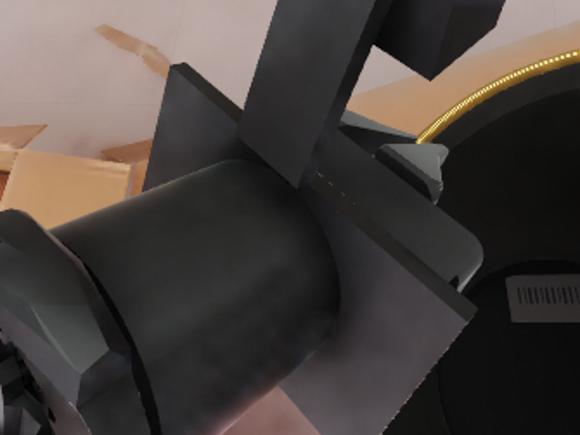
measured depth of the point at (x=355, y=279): 5.3 inches
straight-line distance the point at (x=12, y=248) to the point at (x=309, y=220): 2.6 inches
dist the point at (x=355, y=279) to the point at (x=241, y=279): 1.2 inches
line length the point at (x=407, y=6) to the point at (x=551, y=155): 8.4 inches
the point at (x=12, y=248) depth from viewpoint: 3.5 inches
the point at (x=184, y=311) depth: 4.2 inches
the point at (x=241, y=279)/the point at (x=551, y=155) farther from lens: the point at (x=551, y=155)
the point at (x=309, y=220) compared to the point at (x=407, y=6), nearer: the point at (x=407, y=6)
